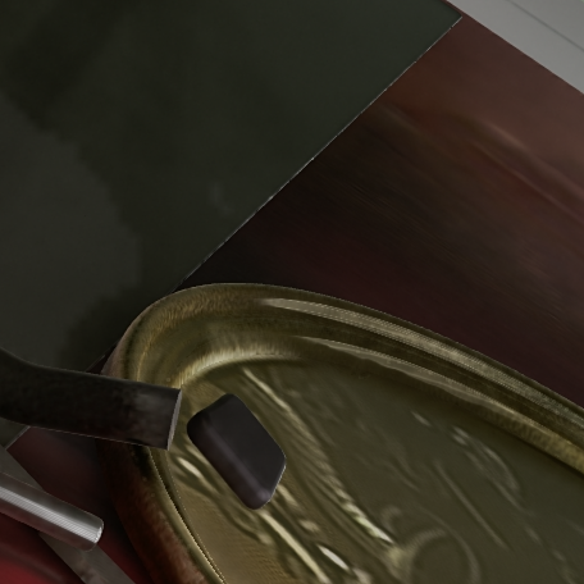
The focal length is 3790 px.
the point at <365, 570> distance to camera:
83.7 centimetres
the point at <514, 579> depth (from camera):
88.3 centimetres
viewer distance to the point at <128, 144>:
99.0 centimetres
farther from lens, the point at <58, 106> or the point at <237, 451>:
the point at <58, 106>
the point at <133, 72> depth:
104.1 centimetres
